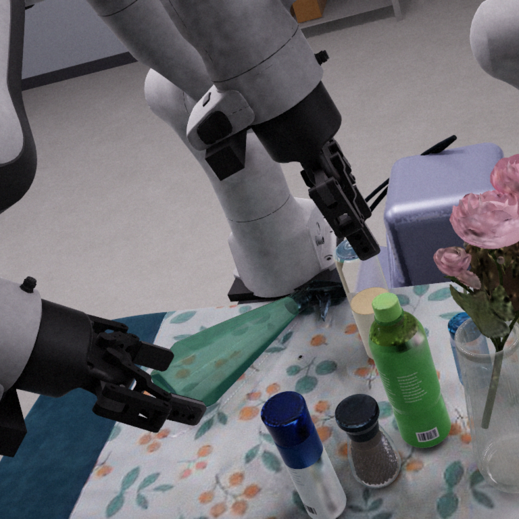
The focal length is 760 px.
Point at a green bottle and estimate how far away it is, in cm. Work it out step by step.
Pixel: (399, 347)
Opposite edges: (383, 387), (435, 369)
Apparent size = √((435 − 383)² + (387 − 369)²) = 55 px
True size ≈ 6.1 cm
Depth = focal length × true size ÷ apparent size = 760 × 6.1 ÷ 55 = 84.3 cm
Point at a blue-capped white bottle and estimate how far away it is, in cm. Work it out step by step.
Pixel: (317, 492)
Opposite edges: (294, 484), (332, 466)
Apparent size = √((332 − 294)² + (484 − 466)²) = 42 px
True size ≈ 4.6 cm
Depth = focal length × true size ÷ apparent size = 760 × 4.6 ÷ 42 = 83.2 cm
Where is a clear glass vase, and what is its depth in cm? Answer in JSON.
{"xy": [515, 451], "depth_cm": 77.3}
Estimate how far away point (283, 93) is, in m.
0.629
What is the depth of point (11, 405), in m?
0.624
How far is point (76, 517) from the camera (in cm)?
98.8
